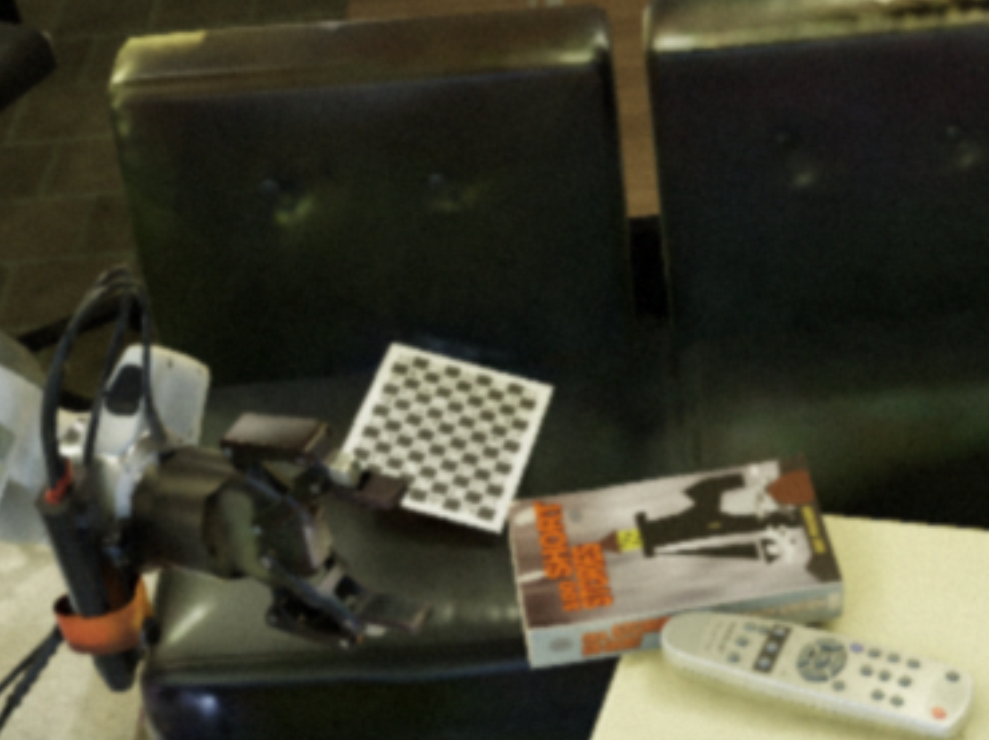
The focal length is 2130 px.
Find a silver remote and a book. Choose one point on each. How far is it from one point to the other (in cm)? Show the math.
Silver remote: pixel (947, 698), depth ≈ 108.0 cm
Book: pixel (741, 556), depth ≈ 115.7 cm
Difference across the image ≈ 12.5 cm
Depth difference = 115.7 - 108.0 = 7.7 cm
Distance = √(difference across the image² + depth difference²) = √(12.5² + 7.7²) = 14.7 cm
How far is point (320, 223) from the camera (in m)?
2.549
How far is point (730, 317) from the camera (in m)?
2.609
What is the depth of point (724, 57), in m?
2.445
